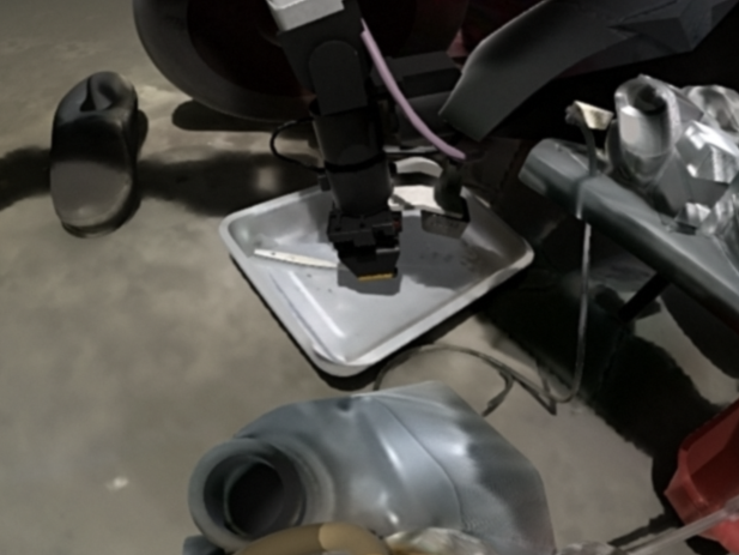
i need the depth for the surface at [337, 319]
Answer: 45.7 centimetres
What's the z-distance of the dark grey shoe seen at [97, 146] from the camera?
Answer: 45.1 centimetres
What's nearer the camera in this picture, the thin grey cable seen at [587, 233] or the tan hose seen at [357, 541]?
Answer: The tan hose
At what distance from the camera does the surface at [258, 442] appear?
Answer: 19.3 centimetres
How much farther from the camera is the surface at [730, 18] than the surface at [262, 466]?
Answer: 3.0 centimetres
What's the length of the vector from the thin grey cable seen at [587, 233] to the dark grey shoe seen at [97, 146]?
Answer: 51.8 centimetres
